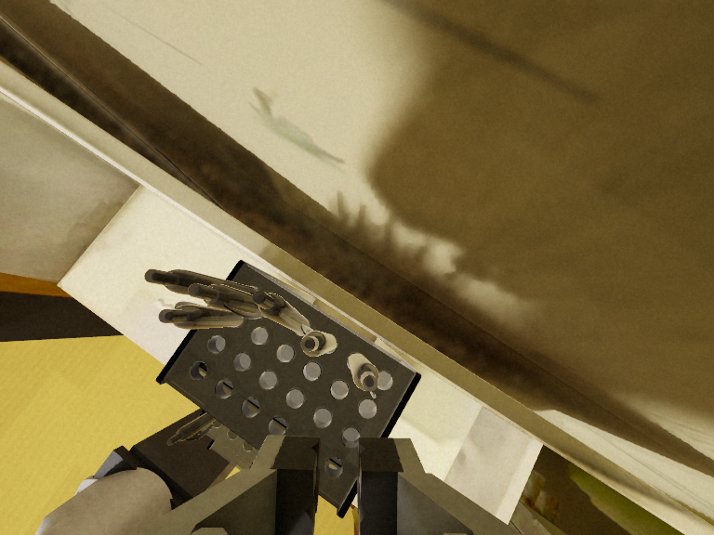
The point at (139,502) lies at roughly 15 inches from the camera.
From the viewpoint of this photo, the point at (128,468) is 17 inches away.
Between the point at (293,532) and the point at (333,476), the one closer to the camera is the point at (293,532).
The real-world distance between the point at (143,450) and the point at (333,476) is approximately 19 inches.
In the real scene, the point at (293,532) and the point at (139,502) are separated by 21 inches, point to point.
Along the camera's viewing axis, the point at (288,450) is 3 inches out.
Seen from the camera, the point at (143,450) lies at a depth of 18 inches.
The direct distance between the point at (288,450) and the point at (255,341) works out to 5 inches.
